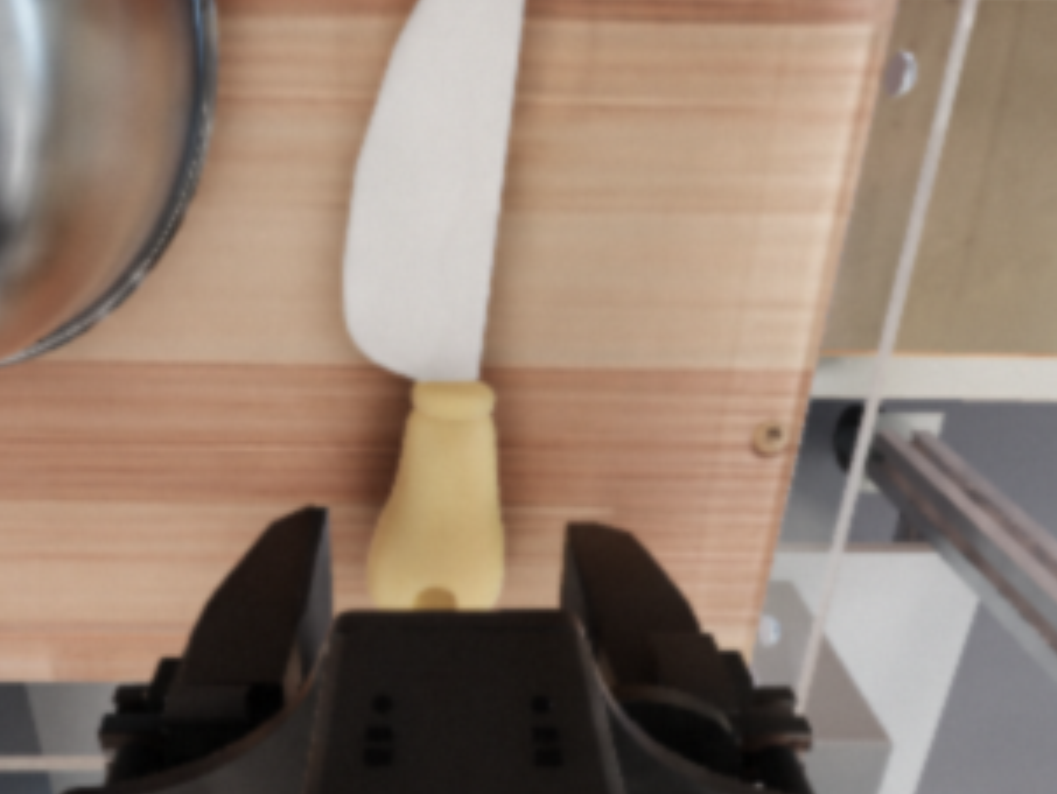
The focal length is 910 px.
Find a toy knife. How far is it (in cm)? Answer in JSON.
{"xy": [442, 117], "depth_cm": 14.9}
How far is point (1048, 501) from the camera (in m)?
0.792
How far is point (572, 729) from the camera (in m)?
0.083
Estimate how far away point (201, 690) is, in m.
0.120
